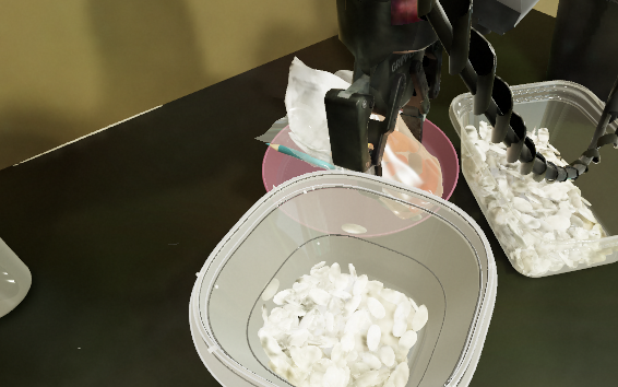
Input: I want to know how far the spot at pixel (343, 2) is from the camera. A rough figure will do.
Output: Maybe 28cm.
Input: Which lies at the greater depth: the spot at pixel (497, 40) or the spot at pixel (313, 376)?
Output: It's the spot at pixel (497, 40).
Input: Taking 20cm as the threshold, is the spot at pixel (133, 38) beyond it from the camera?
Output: yes
